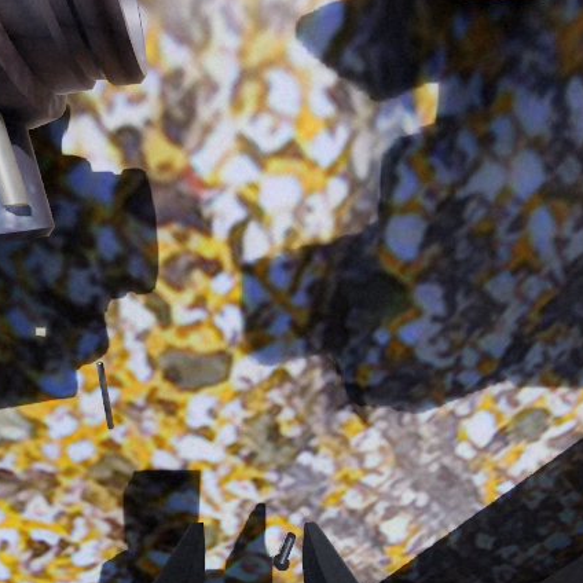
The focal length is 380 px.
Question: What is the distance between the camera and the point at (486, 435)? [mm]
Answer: ~153 mm

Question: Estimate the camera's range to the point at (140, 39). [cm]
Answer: ~7 cm

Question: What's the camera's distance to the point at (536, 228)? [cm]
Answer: ~14 cm

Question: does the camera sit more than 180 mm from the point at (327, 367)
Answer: no

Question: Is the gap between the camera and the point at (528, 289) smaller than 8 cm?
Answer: no

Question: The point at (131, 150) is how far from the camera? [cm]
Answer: ~11 cm

